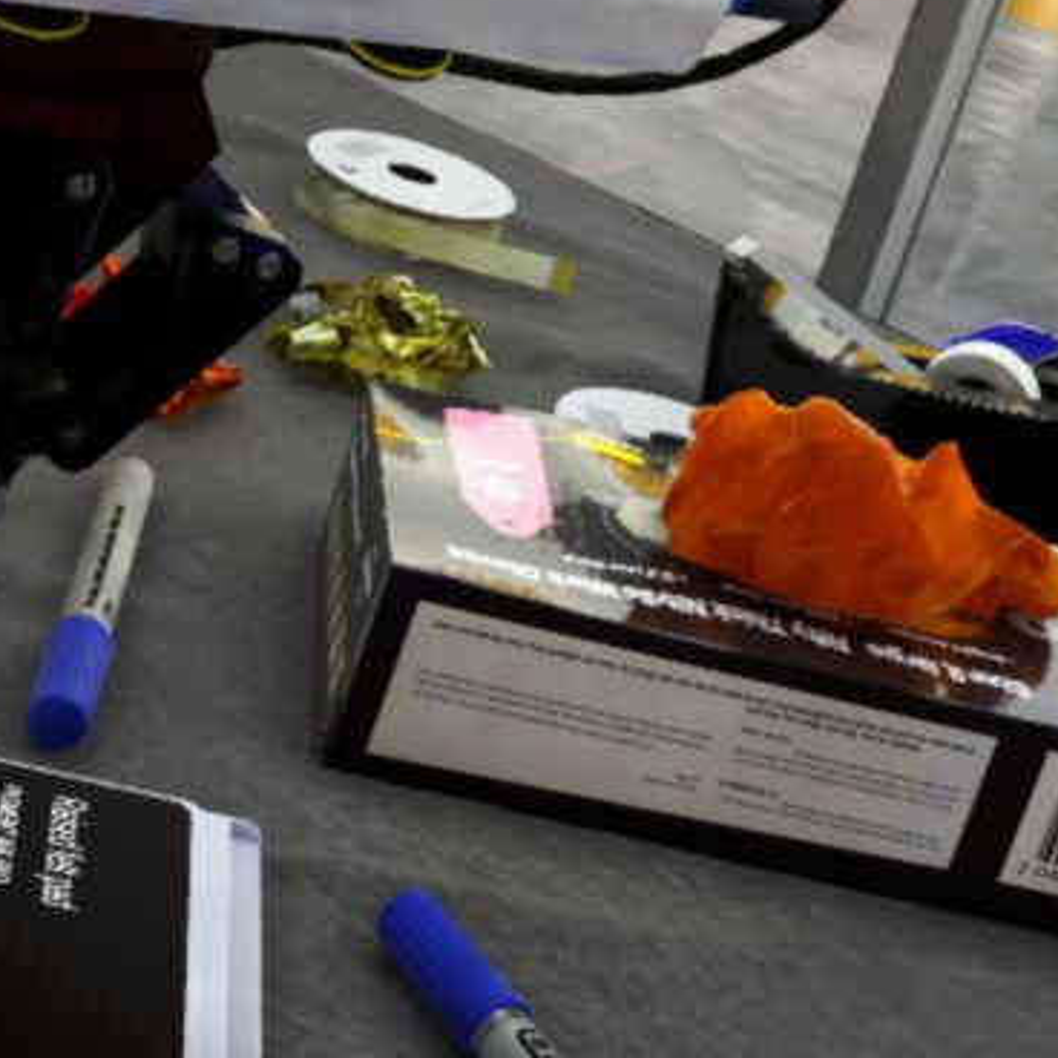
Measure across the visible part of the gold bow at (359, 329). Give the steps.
Physical span ≈ 6.5 cm
Opposite edges: (278, 323), (473, 338)
Span in the image = √((473 − 278)² + (338 − 323)²) = 196 px
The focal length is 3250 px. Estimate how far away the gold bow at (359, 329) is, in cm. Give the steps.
Depth = focal length × physical span ÷ span in the image = 3250 × 6.5 ÷ 196 = 107.8 cm
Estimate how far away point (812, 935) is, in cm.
81.4
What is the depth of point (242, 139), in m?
1.285
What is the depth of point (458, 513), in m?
0.844
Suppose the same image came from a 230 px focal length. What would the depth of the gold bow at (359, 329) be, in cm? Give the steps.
Depth = focal length × physical span ÷ span in the image = 230 × 6.5 ÷ 196 = 7.6 cm
